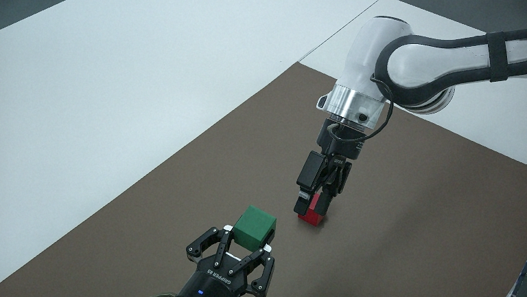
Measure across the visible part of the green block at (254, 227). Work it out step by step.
Real span ≈ 6.7 cm
Opposite edges: (244, 248), (264, 211)
Span in pixels = √((264 − 244)² + (248 − 211)²) = 42 px
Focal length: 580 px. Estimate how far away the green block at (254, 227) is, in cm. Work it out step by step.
Distance = focal length × real span / span in pixels = 580 × 6.7 / 42 = 92.5 cm
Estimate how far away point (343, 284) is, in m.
1.181
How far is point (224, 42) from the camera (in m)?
1.825
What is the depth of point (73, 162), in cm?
139.0
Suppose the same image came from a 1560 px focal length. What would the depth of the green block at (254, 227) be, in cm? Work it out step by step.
Distance = focal length × real span / span in pixels = 1560 × 6.7 / 42 = 248.9 cm
